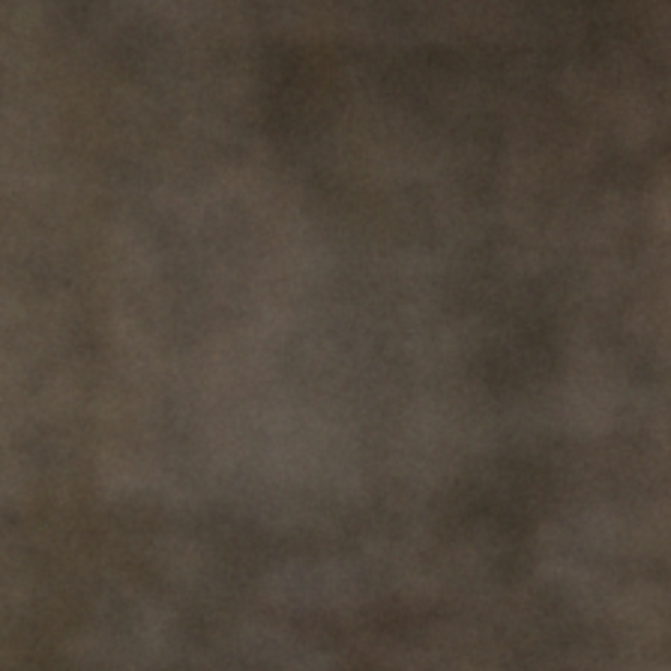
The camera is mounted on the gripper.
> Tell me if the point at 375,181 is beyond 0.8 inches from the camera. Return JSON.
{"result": true}
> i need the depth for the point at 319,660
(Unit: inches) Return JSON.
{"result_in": 2.2}
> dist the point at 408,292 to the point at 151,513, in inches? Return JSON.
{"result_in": 0.5}
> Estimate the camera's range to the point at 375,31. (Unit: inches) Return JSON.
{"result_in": 1.8}
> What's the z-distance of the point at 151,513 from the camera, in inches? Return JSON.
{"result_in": 2.1}
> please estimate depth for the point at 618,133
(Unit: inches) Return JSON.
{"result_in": 1.8}
